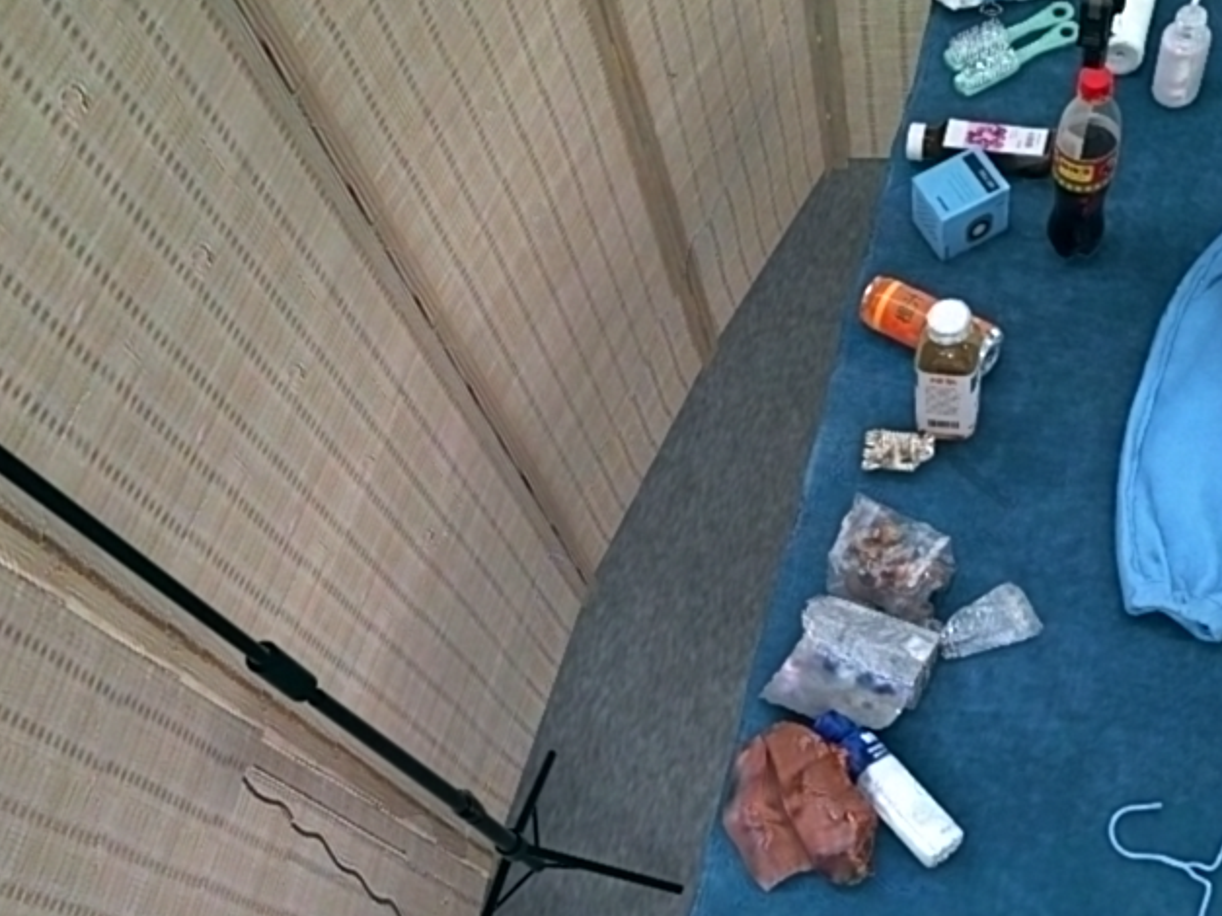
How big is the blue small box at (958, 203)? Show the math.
True size ≈ 10.9 cm
Edge pixels: (918, 225), (1003, 180)
Size in pixels = √((1003 - 918)² + (225 - 180)²) = 96 px
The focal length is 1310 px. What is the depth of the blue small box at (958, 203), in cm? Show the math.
Depth = focal length × true size / size in pixels = 1310 × 10.9 / 96 = 148.7 cm
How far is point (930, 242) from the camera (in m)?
1.50
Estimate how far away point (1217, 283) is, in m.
1.40
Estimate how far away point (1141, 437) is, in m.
1.35
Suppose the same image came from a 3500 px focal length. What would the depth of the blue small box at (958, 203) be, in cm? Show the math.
Depth = focal length × true size / size in pixels = 3500 × 10.9 / 96 = 397.4 cm
